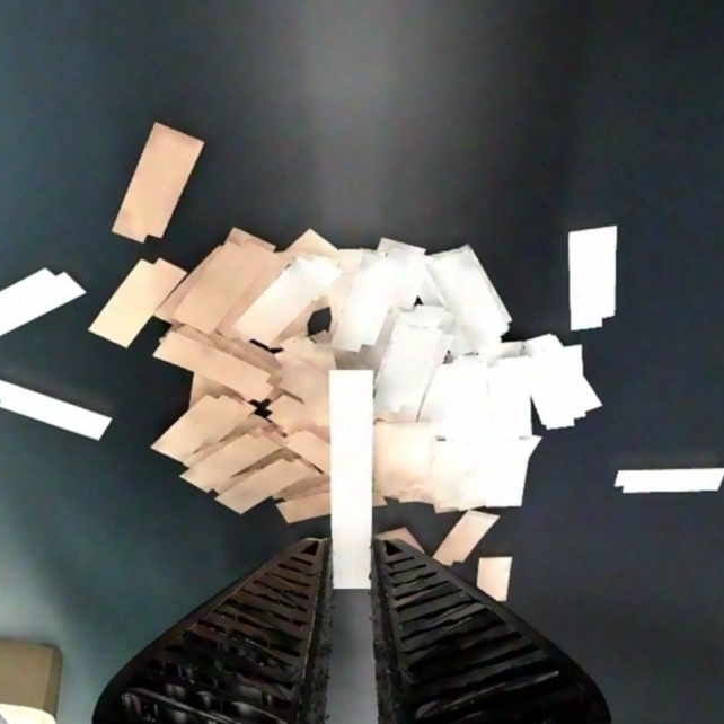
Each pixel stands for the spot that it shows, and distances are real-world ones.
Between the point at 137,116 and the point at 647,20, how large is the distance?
7.5 cm

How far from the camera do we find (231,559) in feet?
0.74

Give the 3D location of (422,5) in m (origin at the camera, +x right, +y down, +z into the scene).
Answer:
(0.008, -0.049, 0.126)

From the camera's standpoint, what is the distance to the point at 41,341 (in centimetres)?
17.2

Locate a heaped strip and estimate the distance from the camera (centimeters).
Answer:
[561,369], 17.3 centimeters

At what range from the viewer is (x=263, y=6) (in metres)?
0.13

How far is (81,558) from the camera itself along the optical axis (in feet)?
0.74

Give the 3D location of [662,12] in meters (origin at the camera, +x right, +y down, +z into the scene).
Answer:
(0.041, -0.048, 0.127)

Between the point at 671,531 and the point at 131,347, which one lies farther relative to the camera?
the point at 671,531

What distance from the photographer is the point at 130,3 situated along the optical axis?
126 mm

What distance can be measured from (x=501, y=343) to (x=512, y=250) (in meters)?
0.02

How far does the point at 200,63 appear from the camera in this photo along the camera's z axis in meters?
0.13

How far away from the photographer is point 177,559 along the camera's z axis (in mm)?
226

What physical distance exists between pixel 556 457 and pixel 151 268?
9.5cm

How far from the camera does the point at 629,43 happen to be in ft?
0.43

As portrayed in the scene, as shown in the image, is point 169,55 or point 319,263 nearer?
point 169,55

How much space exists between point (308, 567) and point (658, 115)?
88 millimetres

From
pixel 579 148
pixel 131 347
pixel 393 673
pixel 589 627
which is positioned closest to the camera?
pixel 393 673
